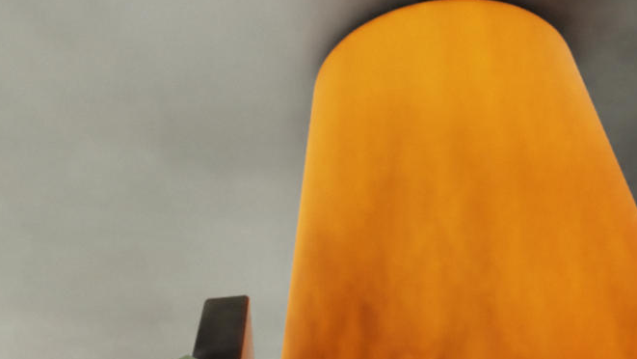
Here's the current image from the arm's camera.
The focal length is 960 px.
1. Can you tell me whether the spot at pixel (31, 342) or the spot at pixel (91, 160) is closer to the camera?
The spot at pixel (91, 160) is in front.
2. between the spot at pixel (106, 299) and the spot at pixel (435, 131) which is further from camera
The spot at pixel (106, 299) sits farther back.
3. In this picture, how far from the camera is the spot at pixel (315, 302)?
160 mm.
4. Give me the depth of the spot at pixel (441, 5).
It's roughly 184 mm from the lens.
